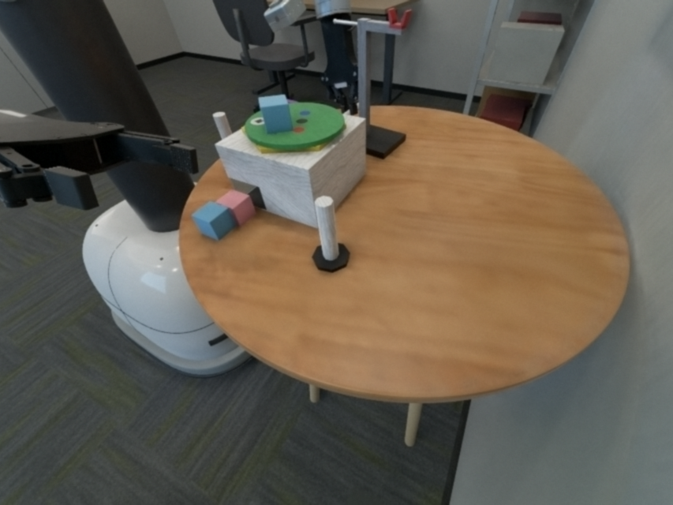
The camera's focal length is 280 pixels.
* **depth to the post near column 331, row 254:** 304mm
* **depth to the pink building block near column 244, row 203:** 361mm
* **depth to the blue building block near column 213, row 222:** 338mm
